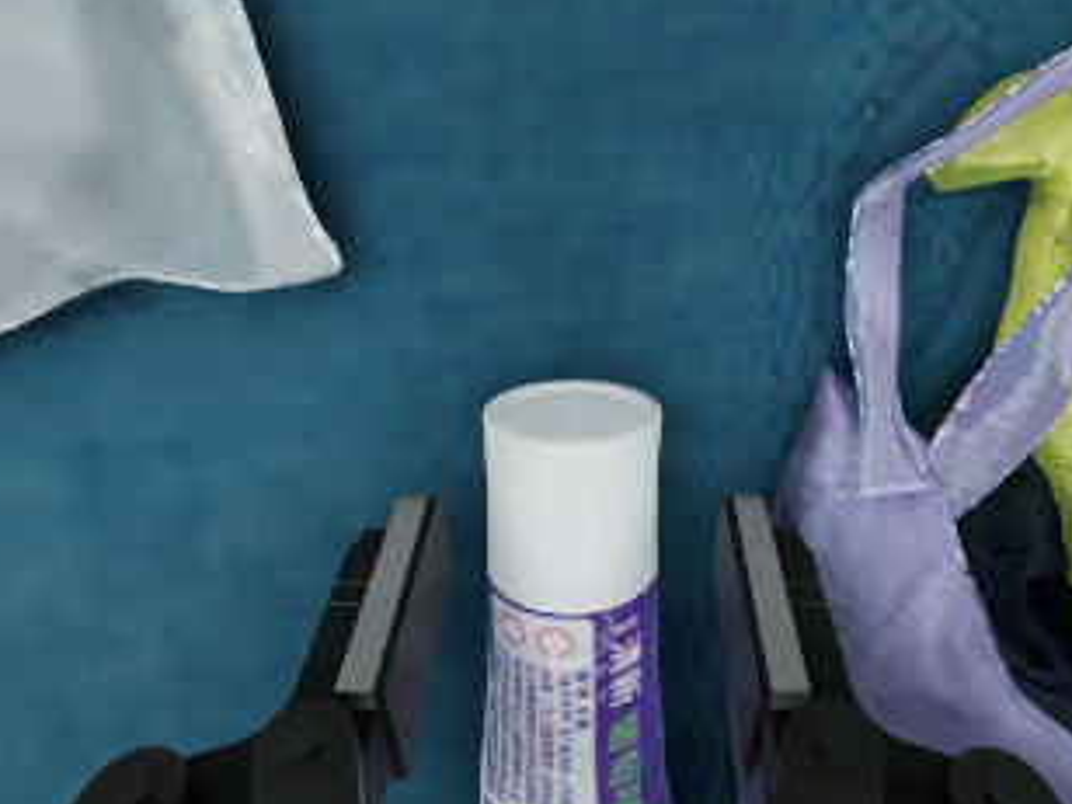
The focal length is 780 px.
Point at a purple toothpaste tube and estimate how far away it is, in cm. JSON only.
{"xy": [593, 701], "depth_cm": 13.6}
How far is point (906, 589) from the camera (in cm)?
14.1
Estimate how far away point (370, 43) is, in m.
0.146
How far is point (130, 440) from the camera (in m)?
0.159
